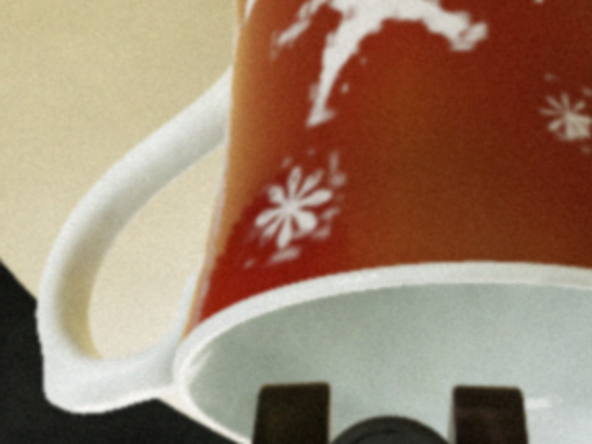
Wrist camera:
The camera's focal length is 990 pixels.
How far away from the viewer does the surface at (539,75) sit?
13 centimetres

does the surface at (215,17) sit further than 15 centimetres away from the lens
yes

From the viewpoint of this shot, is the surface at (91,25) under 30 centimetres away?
yes

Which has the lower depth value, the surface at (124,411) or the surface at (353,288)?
the surface at (353,288)

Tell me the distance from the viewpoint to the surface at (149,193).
21 centimetres

